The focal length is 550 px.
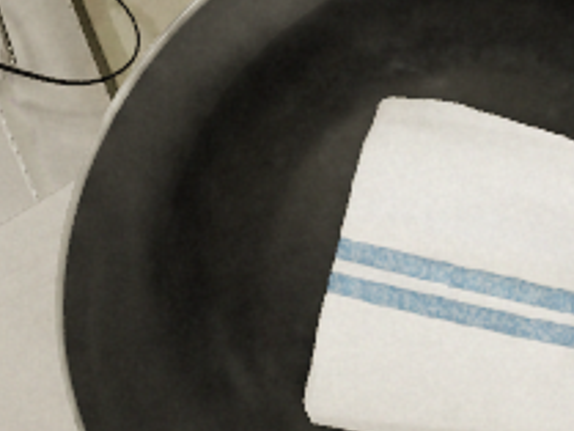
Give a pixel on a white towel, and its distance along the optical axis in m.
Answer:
(451,220), 0.209 m

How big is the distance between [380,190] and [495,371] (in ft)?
0.30

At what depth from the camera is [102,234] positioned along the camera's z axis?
14.1cm

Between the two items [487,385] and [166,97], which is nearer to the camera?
[166,97]

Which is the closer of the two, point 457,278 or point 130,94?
point 130,94

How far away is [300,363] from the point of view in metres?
0.23

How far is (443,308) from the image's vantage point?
21.6 centimetres

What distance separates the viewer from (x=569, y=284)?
0.21 m

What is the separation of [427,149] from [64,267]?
14.0cm

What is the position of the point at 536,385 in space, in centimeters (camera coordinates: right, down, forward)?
(10.6, 7.6, 21.3)

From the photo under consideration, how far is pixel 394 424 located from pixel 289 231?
0.10 m

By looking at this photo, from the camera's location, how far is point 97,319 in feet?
0.48

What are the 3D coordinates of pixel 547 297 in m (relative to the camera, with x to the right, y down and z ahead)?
(0.107, 0.036, 0.208)

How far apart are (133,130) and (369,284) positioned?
4.93 inches

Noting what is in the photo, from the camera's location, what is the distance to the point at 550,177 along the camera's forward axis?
20.0 centimetres

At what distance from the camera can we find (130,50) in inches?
45.63

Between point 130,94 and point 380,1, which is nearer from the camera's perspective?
point 130,94

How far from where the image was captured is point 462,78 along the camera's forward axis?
19.9 cm
